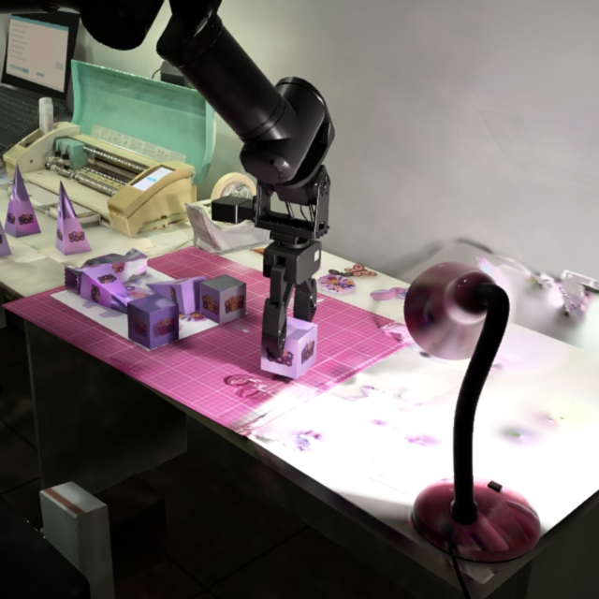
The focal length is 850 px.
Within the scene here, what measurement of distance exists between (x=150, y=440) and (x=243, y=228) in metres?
0.769

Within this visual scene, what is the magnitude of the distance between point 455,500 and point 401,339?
510mm

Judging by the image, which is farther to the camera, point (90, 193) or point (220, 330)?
point (90, 193)

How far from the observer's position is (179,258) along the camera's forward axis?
1737mm

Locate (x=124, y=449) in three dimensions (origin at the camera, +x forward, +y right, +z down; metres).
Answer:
(2.236, -0.457, 0.393)

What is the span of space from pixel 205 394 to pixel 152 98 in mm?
1040

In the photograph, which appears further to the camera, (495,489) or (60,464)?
(60,464)

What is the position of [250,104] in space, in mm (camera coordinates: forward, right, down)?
(1028, -59, -235)

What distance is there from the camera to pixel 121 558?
1896 millimetres

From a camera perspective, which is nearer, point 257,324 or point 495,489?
point 495,489

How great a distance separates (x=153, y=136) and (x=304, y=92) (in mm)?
1048

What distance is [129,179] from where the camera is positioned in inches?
80.55

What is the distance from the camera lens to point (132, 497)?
1.919 metres

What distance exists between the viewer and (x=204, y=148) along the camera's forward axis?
193.9cm

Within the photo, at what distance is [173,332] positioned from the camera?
137.9 centimetres

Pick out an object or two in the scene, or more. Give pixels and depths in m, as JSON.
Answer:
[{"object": "pink desk lamp", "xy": [499, 518], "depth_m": 0.950}, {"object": "paper cube", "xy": [298, 362], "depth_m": 1.248}]

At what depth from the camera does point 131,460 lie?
2.264m

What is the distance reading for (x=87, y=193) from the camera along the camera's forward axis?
2.017 m
